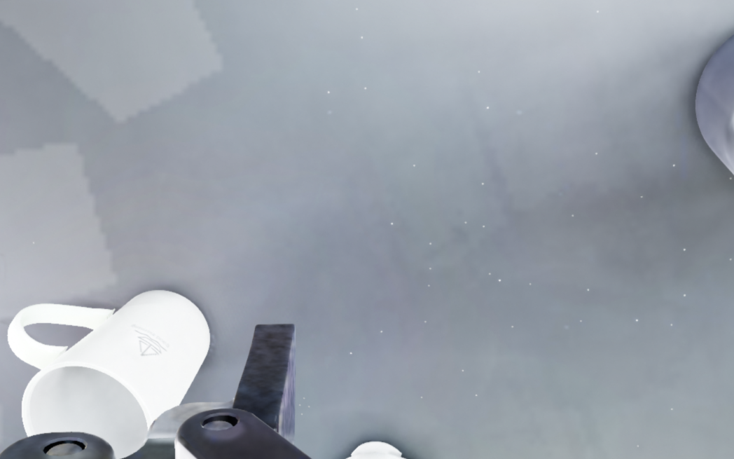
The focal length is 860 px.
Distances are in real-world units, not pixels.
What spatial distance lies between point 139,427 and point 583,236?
12.65 inches

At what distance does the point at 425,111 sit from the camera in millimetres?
545

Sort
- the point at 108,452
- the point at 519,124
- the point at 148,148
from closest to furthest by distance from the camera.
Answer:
the point at 108,452
the point at 519,124
the point at 148,148

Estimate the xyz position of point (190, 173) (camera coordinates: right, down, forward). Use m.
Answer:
(-0.121, -0.038, 0.584)

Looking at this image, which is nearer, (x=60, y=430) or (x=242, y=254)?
(x=60, y=430)

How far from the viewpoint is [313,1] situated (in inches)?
20.97

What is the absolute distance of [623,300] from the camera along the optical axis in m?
0.565

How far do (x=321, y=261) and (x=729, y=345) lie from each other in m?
0.277

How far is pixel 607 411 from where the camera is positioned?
0.594 meters

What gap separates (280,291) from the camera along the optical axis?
0.603 m

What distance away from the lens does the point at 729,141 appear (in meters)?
0.437

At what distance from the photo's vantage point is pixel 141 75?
0.566m

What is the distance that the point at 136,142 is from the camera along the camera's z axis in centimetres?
58.2

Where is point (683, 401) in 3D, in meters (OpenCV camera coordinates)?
(0.215, 0.117, 0.582)

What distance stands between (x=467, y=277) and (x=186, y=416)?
46.2 cm

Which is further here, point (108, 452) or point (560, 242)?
point (560, 242)

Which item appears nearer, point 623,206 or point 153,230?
point 623,206

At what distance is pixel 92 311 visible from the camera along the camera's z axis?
23.07 inches

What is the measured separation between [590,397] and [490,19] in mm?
266

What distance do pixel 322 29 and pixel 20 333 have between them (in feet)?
0.876

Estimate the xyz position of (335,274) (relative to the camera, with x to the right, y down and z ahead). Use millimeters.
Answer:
(-22, 31, 592)

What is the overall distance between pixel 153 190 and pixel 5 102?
11.8 centimetres

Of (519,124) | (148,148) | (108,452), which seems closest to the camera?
(108,452)
